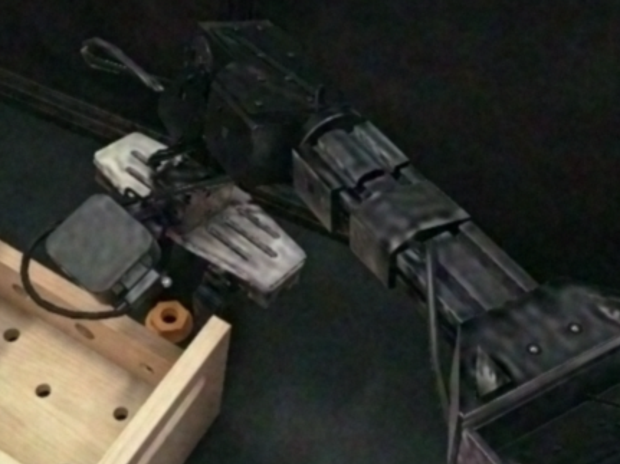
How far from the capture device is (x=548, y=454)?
265 millimetres

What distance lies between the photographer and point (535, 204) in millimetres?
612

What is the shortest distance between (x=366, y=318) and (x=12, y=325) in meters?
0.26

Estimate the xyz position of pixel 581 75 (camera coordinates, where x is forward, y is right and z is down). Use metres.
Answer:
(0.515, 0.168, -0.097)

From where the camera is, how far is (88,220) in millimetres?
481

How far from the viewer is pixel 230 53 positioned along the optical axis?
44.0 centimetres

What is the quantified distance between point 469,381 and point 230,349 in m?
0.36

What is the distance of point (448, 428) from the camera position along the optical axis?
12.35 inches

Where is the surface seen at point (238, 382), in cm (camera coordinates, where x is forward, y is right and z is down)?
(61.1, -5.1, 10.9)

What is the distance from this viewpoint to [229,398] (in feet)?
1.98

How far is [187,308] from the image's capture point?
25.22 inches

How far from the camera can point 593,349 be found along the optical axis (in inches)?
11.77

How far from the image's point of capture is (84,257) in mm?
474

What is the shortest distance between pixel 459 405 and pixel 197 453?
33.6 cm

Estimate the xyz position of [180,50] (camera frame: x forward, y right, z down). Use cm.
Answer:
(63.7, -9.6, -13.4)
